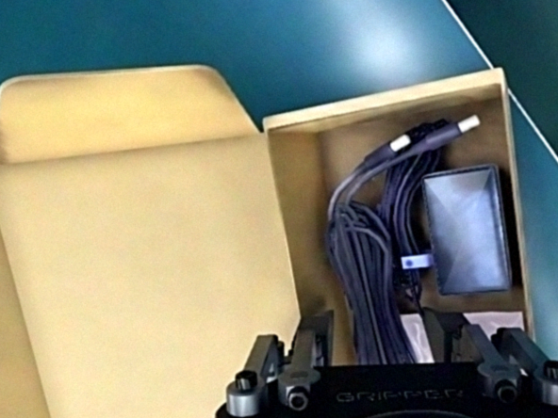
In camera coordinates, the power adapter seen at column 462, row 198 has a depth of 192 mm.
The distance between the camera and the spot at column 59, row 308 comes out to 191 mm.
Along the camera's viewing axis, the spot at column 100, row 113 is 170 mm out.
The distance between the camera and the spot at column 312, row 91 comes out to 251 mm.
As the crow flies, the power adapter seen at column 462, row 198 to the spot at column 73, row 388 is 175 mm.
